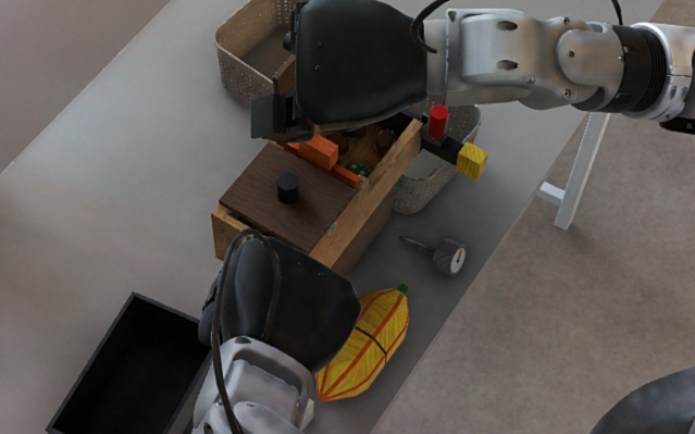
Compute the norm of the vector from the thermometer at (448, 263) to the peg at (437, 123). In mm, please.
=> 122 millimeters
From this vantage point, how far off is the surface at (496, 430) in mm?
=> 1763 millimeters
Tell me the distance between the camera and the surface at (613, 128). In mm, please.
=> 2059 millimeters
Quick one: the peg at (437, 123) nearer the lens than the surface at (478, 331)? Answer yes or no.
=> Yes
So how far away from us is the cover at (274, 187) in this picture in mm?
=> 917 millimeters
